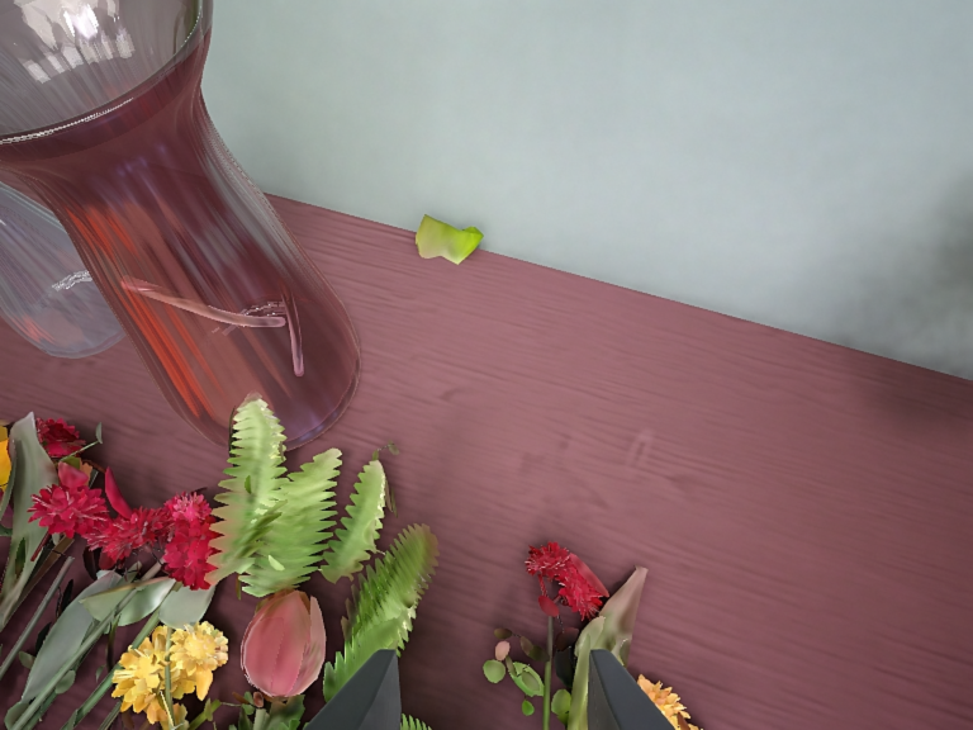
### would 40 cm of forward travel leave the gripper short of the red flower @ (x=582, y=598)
no

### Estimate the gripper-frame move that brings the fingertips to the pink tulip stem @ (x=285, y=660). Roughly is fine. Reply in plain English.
The TCP reaches the pink tulip stem @ (x=285, y=660) after a tool-frame translation of 9 cm to the left, 12 cm down and 13 cm forward.

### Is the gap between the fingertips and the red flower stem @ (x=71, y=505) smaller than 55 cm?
yes

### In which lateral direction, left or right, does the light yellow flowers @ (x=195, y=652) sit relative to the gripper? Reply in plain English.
Pretty sure it's left.

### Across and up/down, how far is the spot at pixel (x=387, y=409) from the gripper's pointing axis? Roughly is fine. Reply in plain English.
To line the gripper up with the spot at pixel (x=387, y=409) in its own frame, it should move 6 cm to the left and 6 cm down.

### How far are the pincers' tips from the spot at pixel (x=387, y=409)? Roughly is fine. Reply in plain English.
Close to 27 cm.

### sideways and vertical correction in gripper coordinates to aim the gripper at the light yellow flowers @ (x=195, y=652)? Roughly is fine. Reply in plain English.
The sideways and vertical offset from the gripper's axis to the light yellow flowers @ (x=195, y=652) is 13 cm to the left and 12 cm down.

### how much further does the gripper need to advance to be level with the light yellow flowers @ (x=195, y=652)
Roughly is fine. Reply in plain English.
The light yellow flowers @ (x=195, y=652) are 14 cm ahead.

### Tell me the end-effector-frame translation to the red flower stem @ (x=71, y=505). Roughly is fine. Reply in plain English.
The hand-frame displacement from the fingertips to the red flower stem @ (x=71, y=505) is 18 cm to the left, 7 cm down and 16 cm forward.

